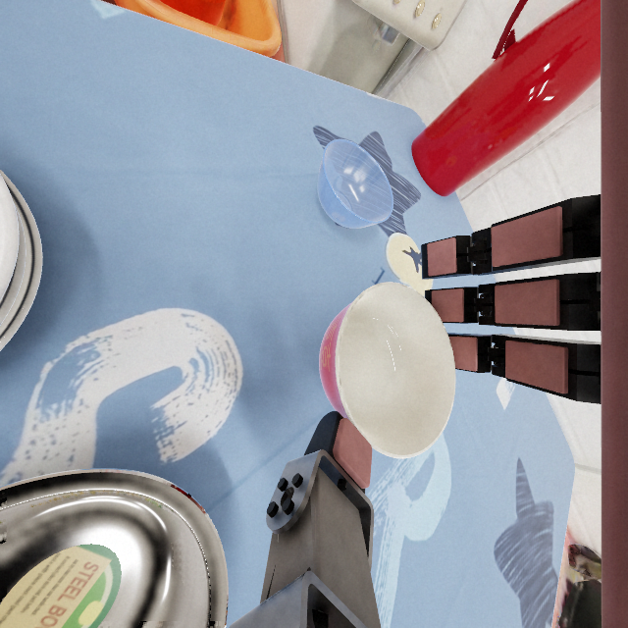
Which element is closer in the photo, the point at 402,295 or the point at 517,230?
the point at 517,230

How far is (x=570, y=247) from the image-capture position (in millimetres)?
102

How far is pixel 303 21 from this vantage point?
36.4cm

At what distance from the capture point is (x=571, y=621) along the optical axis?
0.438 m

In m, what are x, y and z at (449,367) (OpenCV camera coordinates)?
(0.100, 0.039, 0.160)

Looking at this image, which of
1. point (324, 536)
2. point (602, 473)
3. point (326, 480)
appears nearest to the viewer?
point (602, 473)

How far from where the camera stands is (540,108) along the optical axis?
11.32 inches

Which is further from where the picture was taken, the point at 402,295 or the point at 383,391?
the point at 383,391

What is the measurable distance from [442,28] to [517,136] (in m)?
0.254

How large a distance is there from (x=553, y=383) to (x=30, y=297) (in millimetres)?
263

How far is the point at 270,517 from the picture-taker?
0.074m

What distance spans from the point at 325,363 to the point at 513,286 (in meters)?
0.119

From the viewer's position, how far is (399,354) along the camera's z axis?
18.6cm

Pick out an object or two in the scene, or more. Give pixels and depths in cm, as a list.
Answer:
- clear blue plastic bowl [339,189]: 27.3 cm
- red thermos jug [477,118]: 31.8 cm

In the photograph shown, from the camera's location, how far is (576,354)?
10.6cm

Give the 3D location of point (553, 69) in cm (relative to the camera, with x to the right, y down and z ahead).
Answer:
(28.8, -29.4, 26.2)

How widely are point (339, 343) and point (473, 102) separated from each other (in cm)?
44.0

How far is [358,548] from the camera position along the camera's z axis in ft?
0.239
